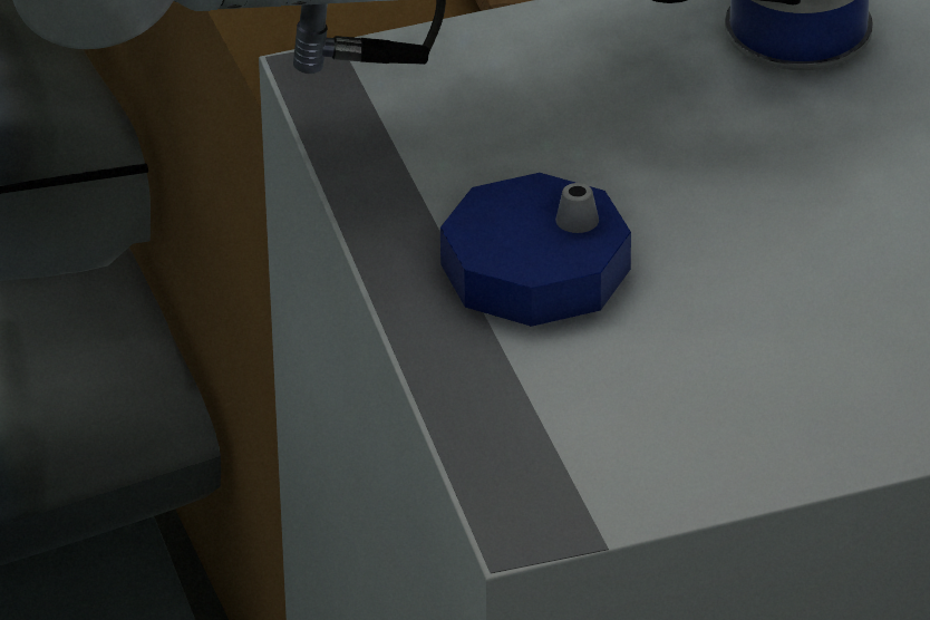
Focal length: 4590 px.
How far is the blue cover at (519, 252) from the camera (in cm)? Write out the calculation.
Actual size ≈ 6.4 cm
Opposite edges: (443, 269), (628, 228)
Apparent size = √((628 - 443)² + (269 - 228)²) = 189 px
Distance from the camera = focal length · actual size / apparent size = 4590 · 6.4 / 189 = 155.4 cm
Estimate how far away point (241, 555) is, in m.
1.91
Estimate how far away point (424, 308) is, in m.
1.54
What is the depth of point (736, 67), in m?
1.65
